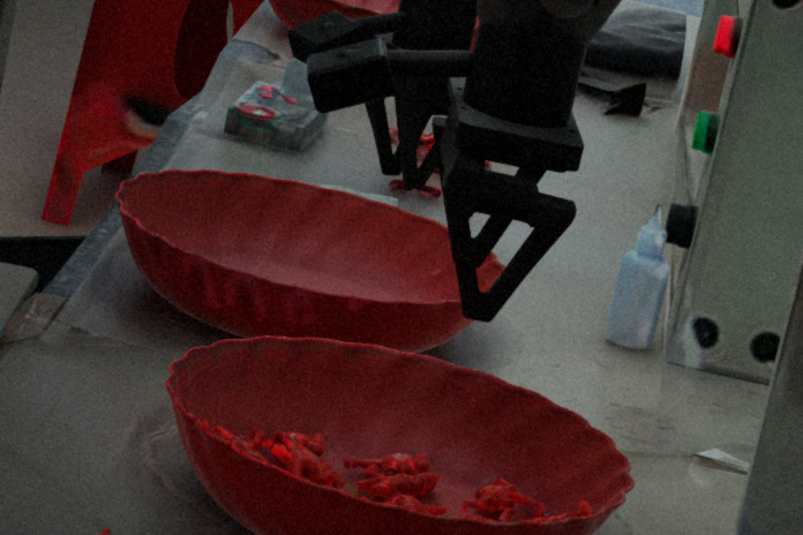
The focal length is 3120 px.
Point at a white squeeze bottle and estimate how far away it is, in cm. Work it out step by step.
Pixel: (633, 294)
Edges: (626, 346), (648, 253)
Size in the image = sqrt((648 - 626)**2 + (346 - 253)**2) = 96 px
Real size ~ 6.3 cm
Depth = focal length * real size / size in the image = 3120 * 6.3 / 96 = 204.8 cm
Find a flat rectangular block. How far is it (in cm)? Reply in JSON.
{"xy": [265, 107], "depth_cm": 234.5}
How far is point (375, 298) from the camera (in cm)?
200.3
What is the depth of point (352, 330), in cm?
184.4
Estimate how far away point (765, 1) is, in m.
1.972
